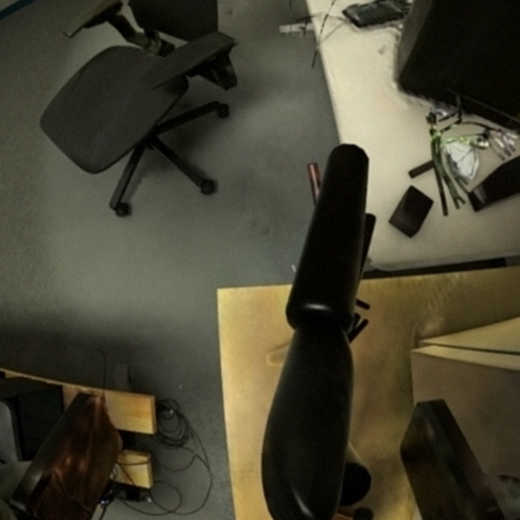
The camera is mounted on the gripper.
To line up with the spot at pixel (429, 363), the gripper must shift right.
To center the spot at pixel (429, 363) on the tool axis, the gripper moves 4.1 in right and 2.5 in down.
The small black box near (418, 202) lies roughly 17.2 in from the fingertips.
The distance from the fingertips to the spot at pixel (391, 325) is 8.6 in.
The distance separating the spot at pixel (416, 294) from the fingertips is 9.3 in.
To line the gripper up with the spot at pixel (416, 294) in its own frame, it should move 5.2 in right and 2.3 in down.
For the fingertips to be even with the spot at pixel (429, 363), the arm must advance 3.5 in.
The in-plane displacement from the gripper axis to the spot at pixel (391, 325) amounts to 4.2 in right and 3.2 in down.
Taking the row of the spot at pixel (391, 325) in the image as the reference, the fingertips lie below it.
